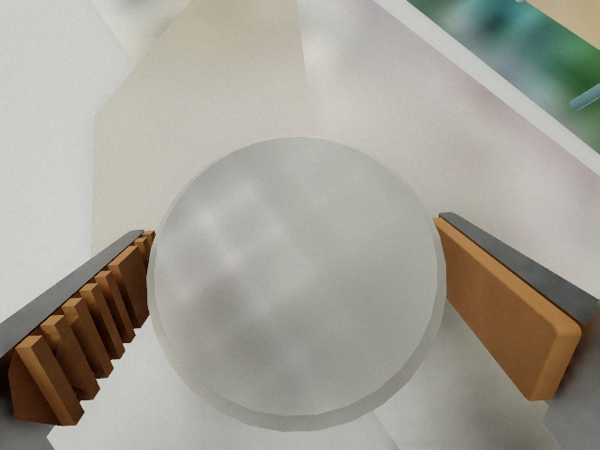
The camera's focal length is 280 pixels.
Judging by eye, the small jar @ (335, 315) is 5.0 cm from the camera.
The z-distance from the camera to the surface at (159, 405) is 8.2 cm.
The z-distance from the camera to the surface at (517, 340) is 4.3 cm.
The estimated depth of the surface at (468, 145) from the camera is 11.1 cm.
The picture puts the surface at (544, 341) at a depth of 3.8 cm.
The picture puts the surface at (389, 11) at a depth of 14.4 cm.
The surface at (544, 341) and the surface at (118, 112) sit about 14.5 cm from each other.
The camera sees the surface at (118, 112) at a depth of 11.5 cm.
